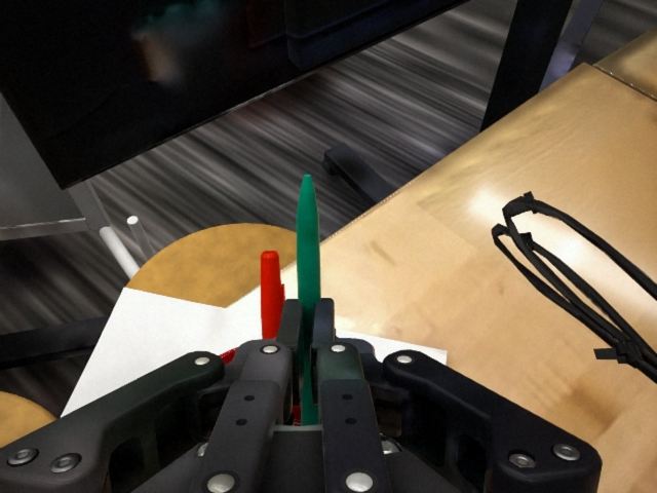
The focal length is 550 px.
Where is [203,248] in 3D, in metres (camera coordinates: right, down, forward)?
(-0.177, 0.002, 0.777)

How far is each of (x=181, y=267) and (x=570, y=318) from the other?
21.40 inches

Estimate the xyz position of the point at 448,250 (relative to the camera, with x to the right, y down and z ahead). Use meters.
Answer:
(0.083, 0.002, 0.379)

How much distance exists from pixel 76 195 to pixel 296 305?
1.175 m

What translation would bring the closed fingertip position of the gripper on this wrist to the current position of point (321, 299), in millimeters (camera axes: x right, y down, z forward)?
(4, -10, -7)

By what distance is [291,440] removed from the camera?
121mm

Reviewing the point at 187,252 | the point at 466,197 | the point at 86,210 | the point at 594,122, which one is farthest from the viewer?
the point at 86,210

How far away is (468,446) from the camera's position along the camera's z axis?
0.136m

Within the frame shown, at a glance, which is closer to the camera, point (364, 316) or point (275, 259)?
point (275, 259)

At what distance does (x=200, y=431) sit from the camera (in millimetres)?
149

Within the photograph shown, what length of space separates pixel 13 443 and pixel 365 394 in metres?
0.077

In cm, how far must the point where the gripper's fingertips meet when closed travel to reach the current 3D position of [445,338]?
16.2

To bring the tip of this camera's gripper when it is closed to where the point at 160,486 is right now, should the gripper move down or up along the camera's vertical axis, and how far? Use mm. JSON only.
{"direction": "down", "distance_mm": 18}

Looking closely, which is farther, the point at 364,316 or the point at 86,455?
the point at 364,316

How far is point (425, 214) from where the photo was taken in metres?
0.397

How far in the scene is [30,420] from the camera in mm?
633

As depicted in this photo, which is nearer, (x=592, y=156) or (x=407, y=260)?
(x=407, y=260)

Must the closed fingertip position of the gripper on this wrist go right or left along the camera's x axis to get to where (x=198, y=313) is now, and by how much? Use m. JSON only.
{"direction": "left", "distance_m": 0.076}

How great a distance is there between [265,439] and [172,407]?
1.83 inches

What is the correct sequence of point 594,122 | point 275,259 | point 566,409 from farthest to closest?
1. point 594,122
2. point 566,409
3. point 275,259

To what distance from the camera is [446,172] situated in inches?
16.61

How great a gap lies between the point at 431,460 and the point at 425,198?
28.2 centimetres

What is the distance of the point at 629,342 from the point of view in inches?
5.27

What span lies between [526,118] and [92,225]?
3.677ft

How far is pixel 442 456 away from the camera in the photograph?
0.145m

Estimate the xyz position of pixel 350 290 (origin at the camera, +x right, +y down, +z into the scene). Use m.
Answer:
(0.015, 0.029, 0.360)

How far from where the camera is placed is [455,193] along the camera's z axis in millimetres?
409
